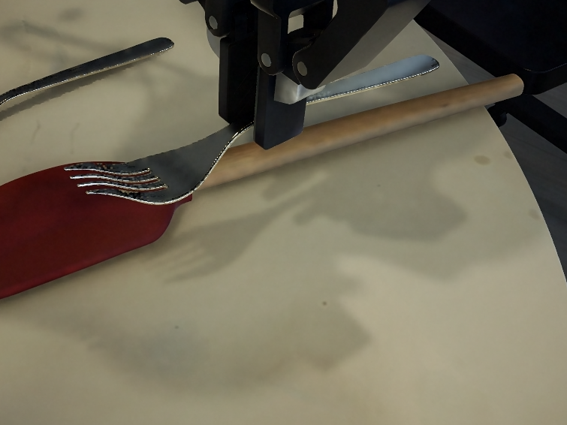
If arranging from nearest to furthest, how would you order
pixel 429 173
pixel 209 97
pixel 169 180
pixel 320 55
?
pixel 320 55 → pixel 169 180 → pixel 429 173 → pixel 209 97

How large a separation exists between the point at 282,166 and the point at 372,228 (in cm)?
6.1

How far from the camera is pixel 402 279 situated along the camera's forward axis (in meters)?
0.373

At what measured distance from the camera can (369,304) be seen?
360 mm

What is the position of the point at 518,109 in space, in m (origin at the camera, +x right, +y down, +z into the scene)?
(0.475, -0.209, 1.659)

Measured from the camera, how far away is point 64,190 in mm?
378

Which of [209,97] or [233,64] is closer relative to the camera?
[233,64]

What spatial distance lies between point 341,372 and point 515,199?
14.8cm

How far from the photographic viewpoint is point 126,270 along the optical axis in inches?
14.34

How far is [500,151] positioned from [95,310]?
23.5cm

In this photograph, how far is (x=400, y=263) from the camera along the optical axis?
1.249 ft

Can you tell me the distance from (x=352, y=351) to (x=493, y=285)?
7.9 centimetres

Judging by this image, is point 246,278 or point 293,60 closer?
point 293,60

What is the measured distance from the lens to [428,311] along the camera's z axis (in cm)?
36.0

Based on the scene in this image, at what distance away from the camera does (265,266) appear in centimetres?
37.3

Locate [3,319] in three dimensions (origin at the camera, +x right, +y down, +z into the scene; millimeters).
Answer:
(-114, 43, 340)

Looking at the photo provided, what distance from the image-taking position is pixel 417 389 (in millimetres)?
329

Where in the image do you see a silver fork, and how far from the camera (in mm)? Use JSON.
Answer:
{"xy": [185, 164], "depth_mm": 326}
